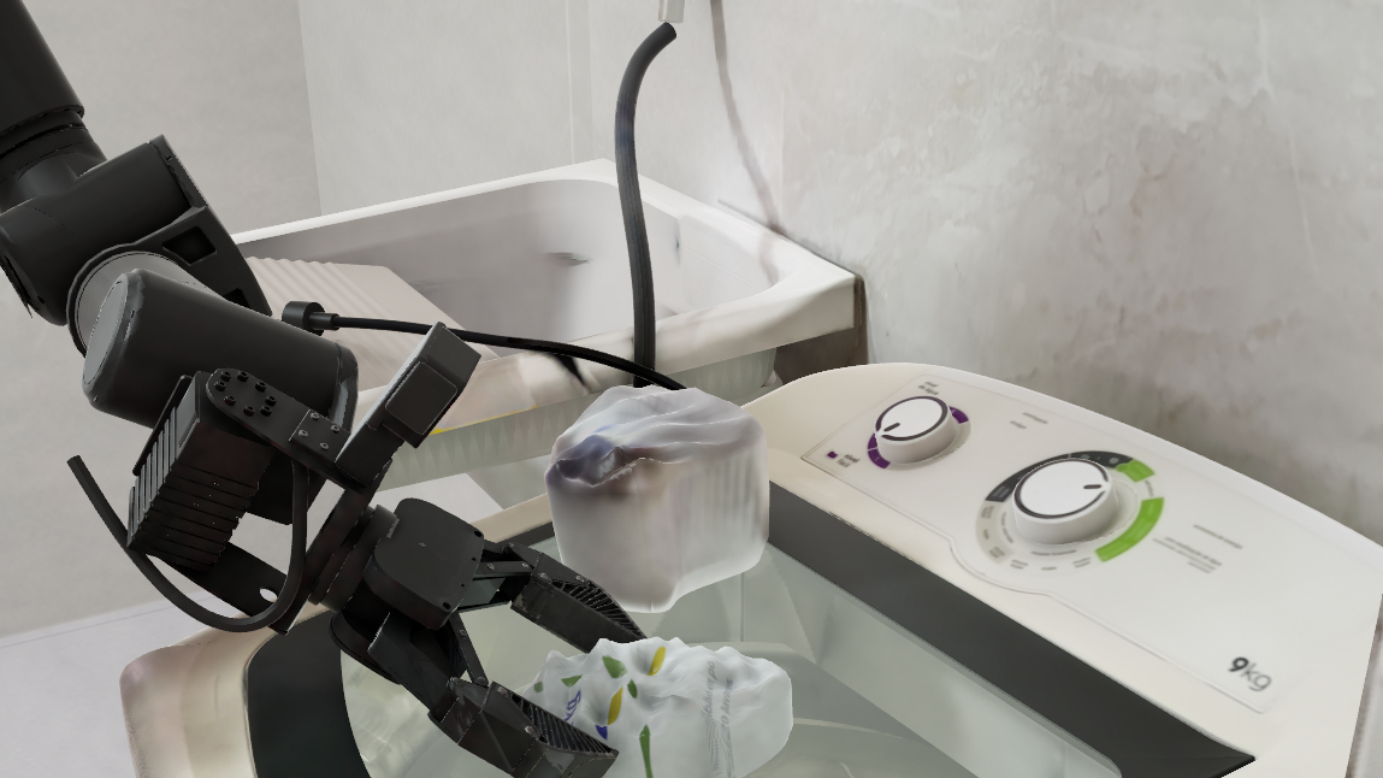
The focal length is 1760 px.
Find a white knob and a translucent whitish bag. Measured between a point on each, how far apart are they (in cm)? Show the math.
White knob: pixel (1083, 497), depth: about 102.0 cm
Translucent whitish bag: pixel (663, 471), depth: about 98.1 cm
Gap across the image: about 24.5 cm
Depth gap = 102.0 - 98.1 = 3.9 cm
Straight-line distance = sqrt(gap across the image^2 + depth gap^2) = sqrt(24.5^2 + 3.9^2) = 24.8 cm
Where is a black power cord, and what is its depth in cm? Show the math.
Position in the image: (597, 355)
Edge pixels: (458, 328), (672, 379)
Span in pixels = sqrt((672 - 458)^2 + (379 - 328)^2) = 220 px
Real span: about 17.4 cm
Distance from the camera = focal length * real span / span in pixels = 1760 * 17.4 / 220 = 139.2 cm
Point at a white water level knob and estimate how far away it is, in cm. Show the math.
Position in the image: (927, 428)
Edge pixels: (877, 441), (953, 416)
Span in pixels = sqrt((953 - 877)^2 + (441 - 416)^2) = 80 px
Real span: about 5.1 cm
Distance from the camera = focal length * real span / span in pixels = 1760 * 5.1 / 80 = 112.2 cm
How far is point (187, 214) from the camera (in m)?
1.067
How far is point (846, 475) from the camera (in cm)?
115.2
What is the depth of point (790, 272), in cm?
146.0
